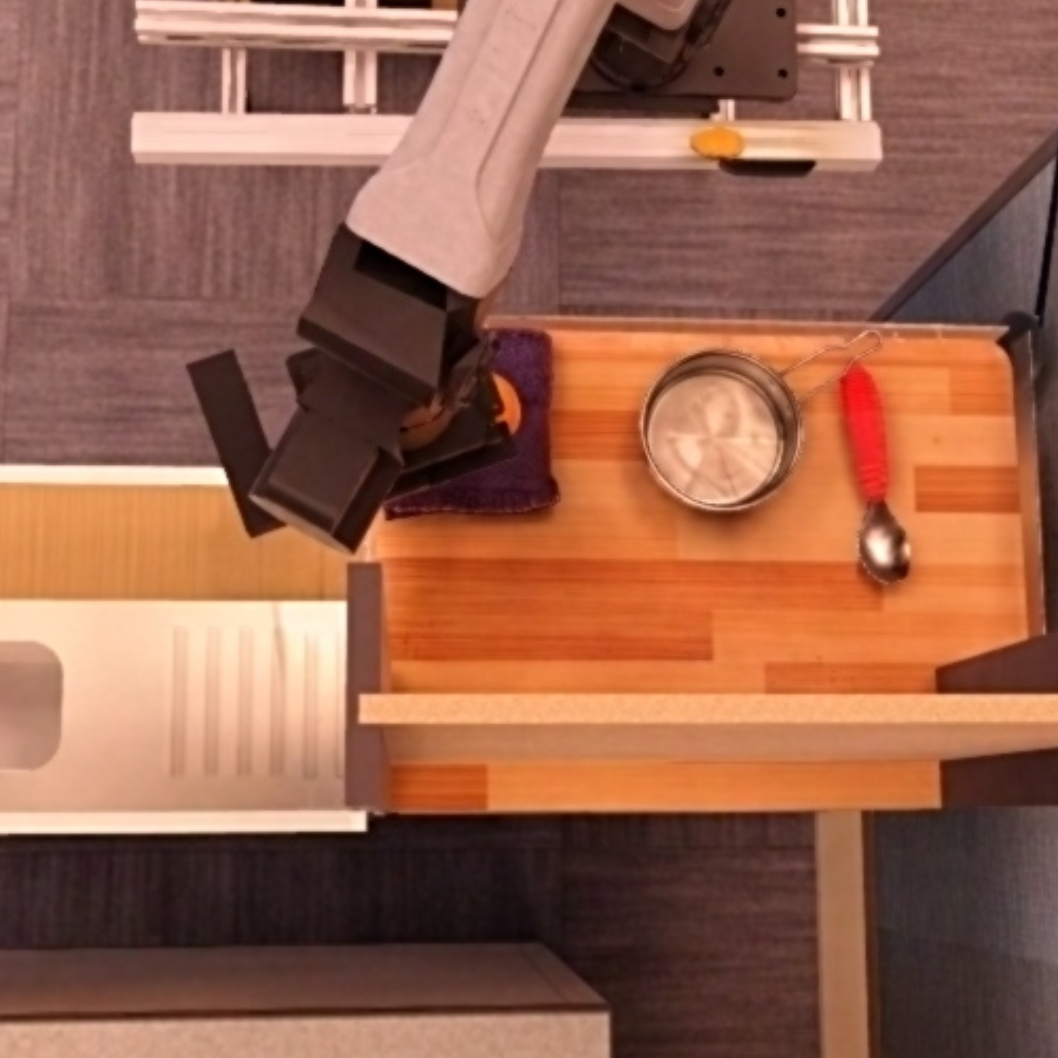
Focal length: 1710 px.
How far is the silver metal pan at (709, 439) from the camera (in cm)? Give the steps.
True span ≈ 8.3 cm
Edge pixels: (757, 357), (774, 494)
Span in the image = √((774 - 757)² + (494 - 357)²) = 138 px
Distance from the camera = focal length × true span / span in the image = 1710 × 8.3 / 138 = 102.8 cm
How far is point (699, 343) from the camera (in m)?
1.048
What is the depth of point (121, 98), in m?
1.586
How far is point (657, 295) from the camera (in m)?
1.608
